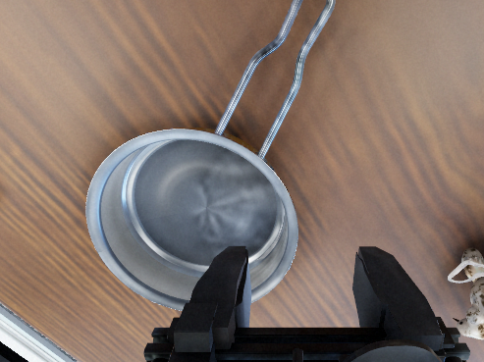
(1) Is the target, the spot at pixel (168, 235), left or right of where the fingers are?
Solution: left
(2) Is the target, the silver metal pot at (154, 251), left or right of where the fingers are?
Solution: left
(3) Is the target, the spot at pixel (151, 27), left or right of where the fingers are?
Solution: left
(4) Is the target, the spot at pixel (191, 275), left or right of where the fingers are?
Solution: left
